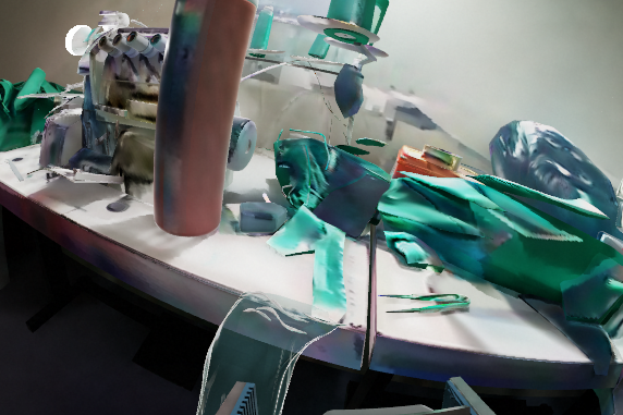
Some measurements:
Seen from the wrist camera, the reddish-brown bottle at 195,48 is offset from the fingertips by 12.9 cm to the left.
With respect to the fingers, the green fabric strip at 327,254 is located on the left.
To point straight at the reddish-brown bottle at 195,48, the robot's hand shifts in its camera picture up.
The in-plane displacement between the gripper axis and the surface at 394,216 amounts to 8.1 cm to the right and 9.5 cm up.
